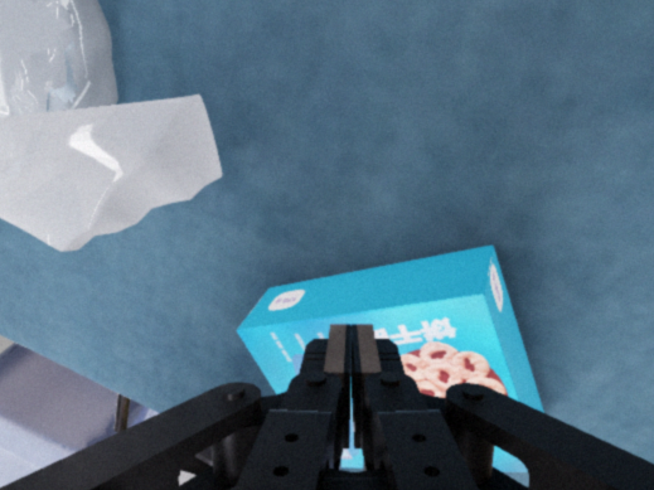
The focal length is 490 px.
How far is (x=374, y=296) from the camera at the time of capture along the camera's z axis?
26.8 cm

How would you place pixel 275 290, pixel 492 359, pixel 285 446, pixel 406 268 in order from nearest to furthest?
1. pixel 285 446
2. pixel 492 359
3. pixel 406 268
4. pixel 275 290

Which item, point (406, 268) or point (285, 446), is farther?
point (406, 268)

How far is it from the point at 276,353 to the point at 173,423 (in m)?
0.206

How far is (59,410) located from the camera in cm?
62.9

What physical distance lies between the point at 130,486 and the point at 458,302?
18.0 cm

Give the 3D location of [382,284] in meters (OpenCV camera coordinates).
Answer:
(0.032, 0.023, 0.277)

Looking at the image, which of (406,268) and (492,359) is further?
(406,268)

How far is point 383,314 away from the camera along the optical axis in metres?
0.255

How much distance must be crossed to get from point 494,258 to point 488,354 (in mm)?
51

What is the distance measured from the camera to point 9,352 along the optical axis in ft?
2.230

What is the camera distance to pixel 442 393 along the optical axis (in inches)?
10.57

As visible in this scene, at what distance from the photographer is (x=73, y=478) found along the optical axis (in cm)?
8.2

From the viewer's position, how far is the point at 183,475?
19.38 inches

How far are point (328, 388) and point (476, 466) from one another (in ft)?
0.121

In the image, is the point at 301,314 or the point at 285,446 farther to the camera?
the point at 301,314

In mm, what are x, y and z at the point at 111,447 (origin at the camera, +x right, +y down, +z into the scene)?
(-40, 38, 90)

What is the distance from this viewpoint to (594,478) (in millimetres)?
79

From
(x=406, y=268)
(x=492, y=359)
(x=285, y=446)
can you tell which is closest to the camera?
(x=285, y=446)

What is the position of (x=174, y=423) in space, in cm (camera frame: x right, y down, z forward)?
(-3.0, 3.6, 9.7)

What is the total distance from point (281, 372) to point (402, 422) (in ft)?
0.758

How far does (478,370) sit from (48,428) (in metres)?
0.575

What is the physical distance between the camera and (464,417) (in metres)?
0.101
